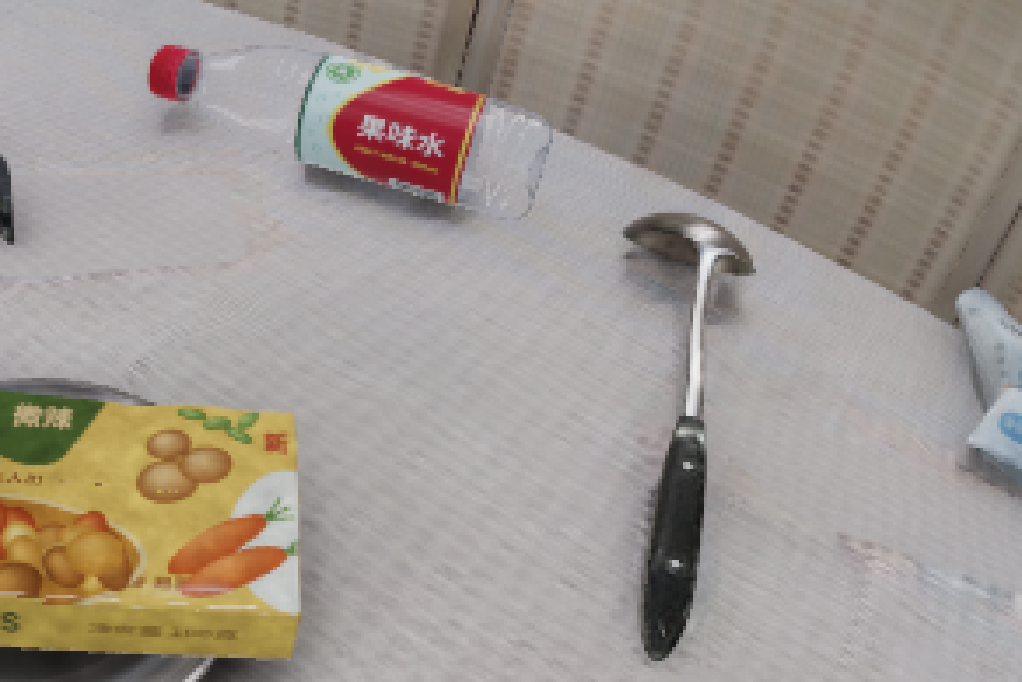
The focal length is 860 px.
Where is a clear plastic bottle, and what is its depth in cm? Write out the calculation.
Pixel: (264, 106)
Edges: (345, 174), (376, 66)
Size in the image = sqrt((376 - 345)**2 + (174 - 66)**2) = 112 px
Physical size ~ 6.0 cm
Depth = focal length * physical size / size in the image = 860 * 6.0 / 112 = 46.1 cm
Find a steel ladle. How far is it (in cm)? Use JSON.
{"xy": [673, 543], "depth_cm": 27.9}
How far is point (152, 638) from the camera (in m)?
0.205
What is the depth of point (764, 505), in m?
0.321
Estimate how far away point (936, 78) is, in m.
0.554
